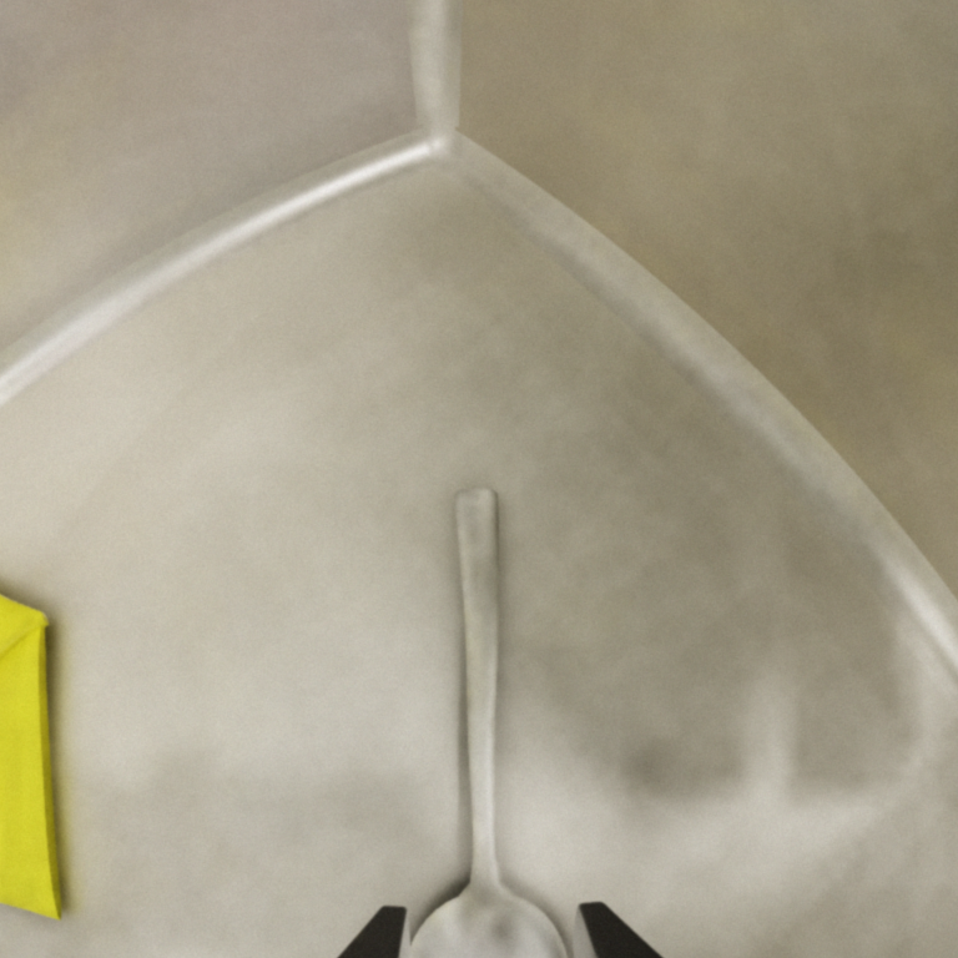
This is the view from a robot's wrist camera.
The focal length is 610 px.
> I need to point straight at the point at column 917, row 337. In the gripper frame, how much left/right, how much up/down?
Move 3.9 inches right and 4.2 inches up.
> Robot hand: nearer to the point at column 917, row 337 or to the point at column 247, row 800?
It would be the point at column 247, row 800.
